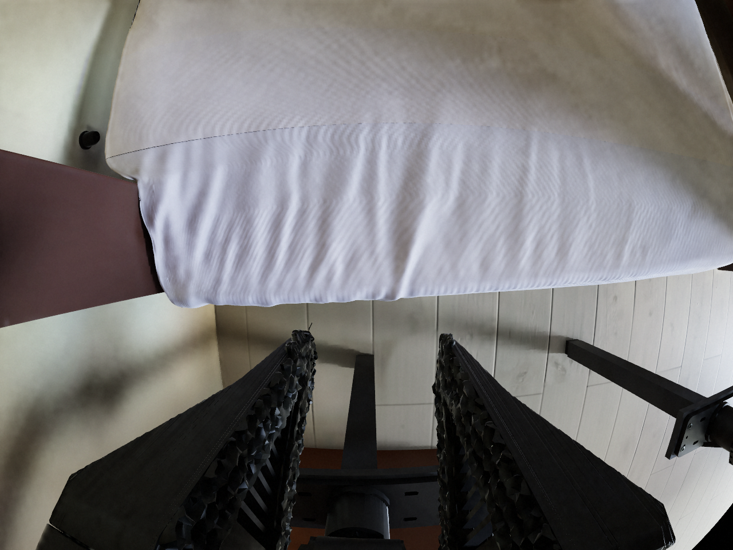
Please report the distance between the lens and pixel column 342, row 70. 0.287 metres.
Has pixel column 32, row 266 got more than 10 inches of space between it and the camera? No.
